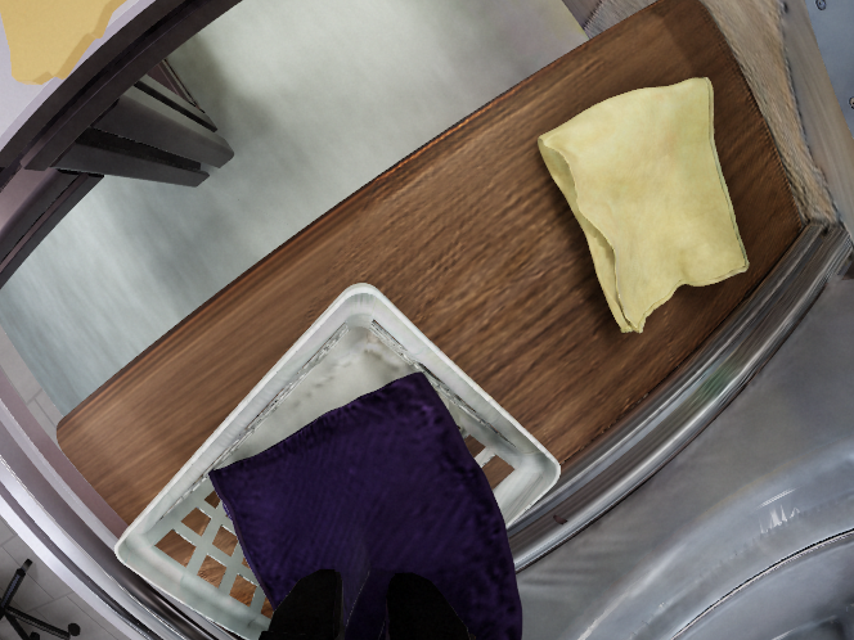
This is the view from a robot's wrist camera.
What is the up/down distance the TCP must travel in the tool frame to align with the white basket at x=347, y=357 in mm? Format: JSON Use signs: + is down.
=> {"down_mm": -69}
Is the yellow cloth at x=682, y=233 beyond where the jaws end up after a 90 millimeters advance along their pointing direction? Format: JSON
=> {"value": false}
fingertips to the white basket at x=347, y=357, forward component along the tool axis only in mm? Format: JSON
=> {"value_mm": 74}
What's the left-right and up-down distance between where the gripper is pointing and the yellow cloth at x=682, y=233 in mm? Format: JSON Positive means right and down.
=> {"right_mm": 151, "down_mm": -124}
